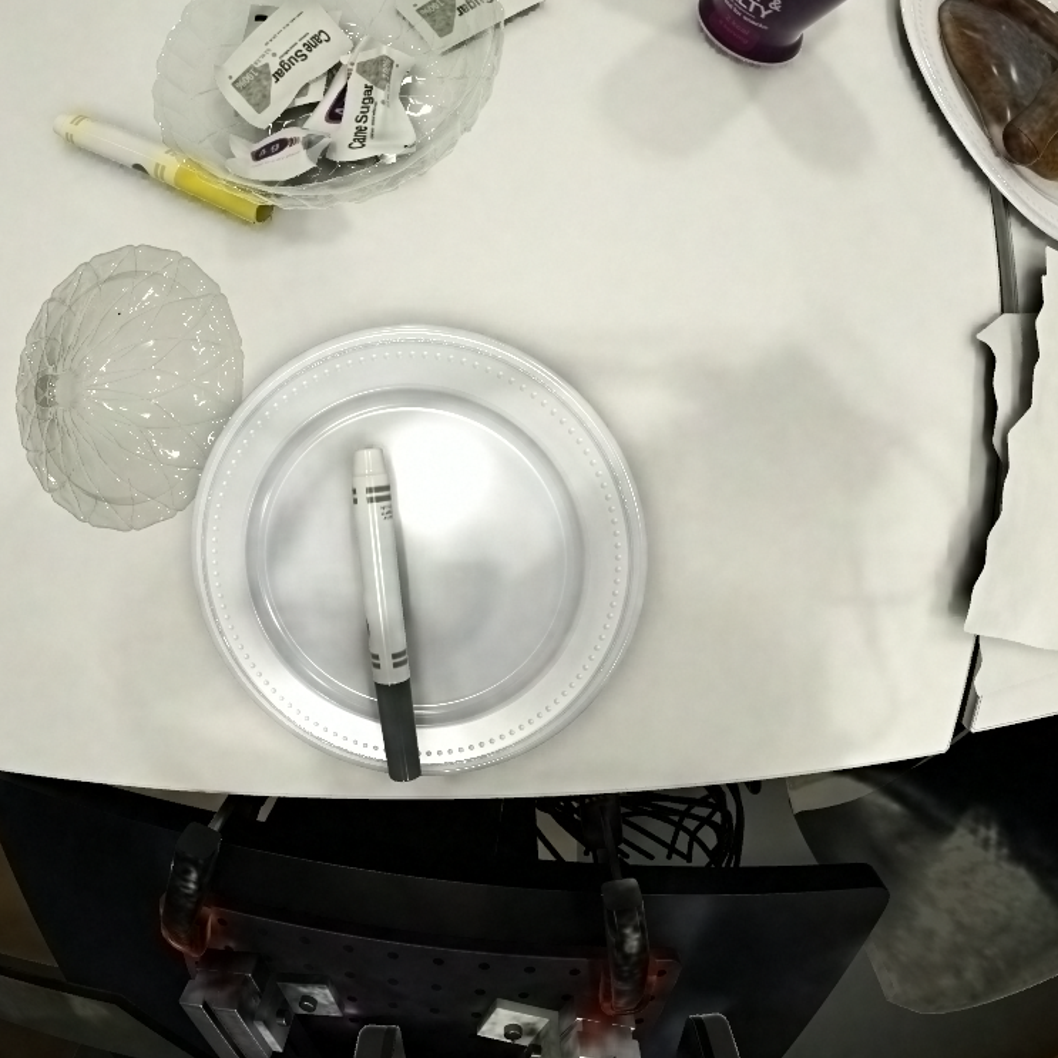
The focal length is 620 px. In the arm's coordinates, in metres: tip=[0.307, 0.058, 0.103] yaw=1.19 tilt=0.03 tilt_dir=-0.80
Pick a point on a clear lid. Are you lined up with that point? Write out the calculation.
Clear lid: at (124, 389)
Going straight down, the gripper lands at: (525, 652)
Offset right in the image ≈ -0.157 m
Offset up in the image ≈ 0.117 m
Image right, in the arm's axes = (cos(yaw), sin(yaw)) = (cos(1.19), sin(1.19)) = (0.372, 0.928)
Image up, in the arm's axes = (-sin(yaw), cos(yaw)) = (-0.928, 0.372)
Move = offset right * image right + offset up * image up = -0.157 * (0.372, 0.928) + 0.117 * (-0.928, 0.372) = (-0.167, -0.102) m
Target = tip + move = (0.307, 0.058) + (-0.167, -0.102) = (0.140, -0.044) m
Distance to move = sqrt((-0.167)^2 + (-0.102)^2) = 0.196 m
Lined up (within 0.02 m)? 0.196 >= 0.02, so no
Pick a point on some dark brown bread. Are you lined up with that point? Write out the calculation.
Dark brown bread: at (1021, 148)
Going straight down, the gripper lands at: (525, 652)
Offset right in the image ≈ 0.231 m
Offset up in the image ≈ 0.253 m
Image right, in the arm's axes = (cos(yaw), sin(yaw)) = (cos(1.19), sin(1.19)) = (0.372, 0.928)
Image up, in the arm's axes = (-sin(yaw), cos(yaw)) = (-0.928, 0.372)
Move = offset right * image right + offset up * image up = 0.231 * (0.372, 0.928) + 0.253 * (-0.928, 0.372) = (-0.149, 0.308) m
Target = tip + move = (0.307, 0.058) + (-0.149, 0.308) = (0.158, 0.366) m
Distance to move = sqrt((-0.149)^2 + 0.308^2) = 0.342 m
Lined up (within 0.02 m)? 0.342 >= 0.02, so no
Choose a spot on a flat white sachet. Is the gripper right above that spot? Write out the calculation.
Flat white sachet: at (312, 50)
Going straight down, the gripper lands at: (525, 652)
Offset right in the image ≈ -0.084 m
Offset up in the image ≈ 0.255 m
Image right, in the arm's axes = (cos(yaw), sin(yaw)) = (cos(1.19), sin(1.19)) = (0.372, 0.928)
Image up, in the arm's axes = (-sin(yaw), cos(yaw)) = (-0.928, 0.372)
Move = offset right * image right + offset up * image up = -0.084 * (0.372, 0.928) + 0.255 * (-0.928, 0.372) = (-0.268, 0.017) m
Target = tip + move = (0.307, 0.058) + (-0.268, 0.017) = (0.039, 0.075) m
Distance to move = sqrt((-0.268)^2 + 0.017^2) = 0.269 m
Lined up (within 0.02 m)? 0.269 >= 0.02, so no
